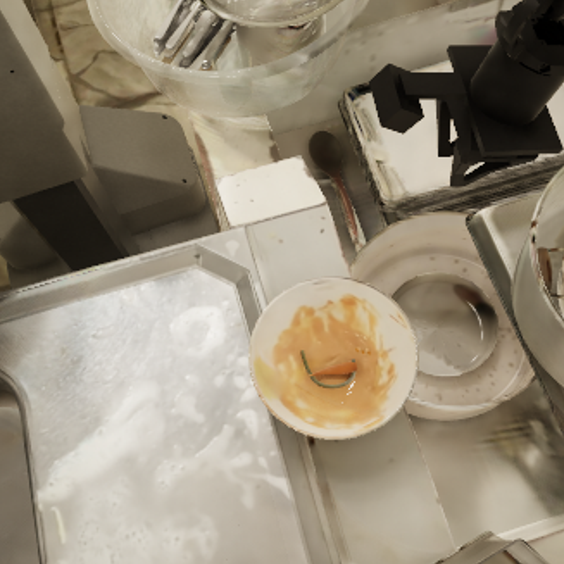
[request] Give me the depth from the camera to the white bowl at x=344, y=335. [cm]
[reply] 74.8 cm
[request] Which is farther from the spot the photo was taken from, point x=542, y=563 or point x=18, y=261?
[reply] point x=18, y=261
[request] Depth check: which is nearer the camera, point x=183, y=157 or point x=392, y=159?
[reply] point x=392, y=159
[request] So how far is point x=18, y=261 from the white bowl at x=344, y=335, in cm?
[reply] 101.4 cm
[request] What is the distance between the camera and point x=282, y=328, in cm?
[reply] 72.7 cm
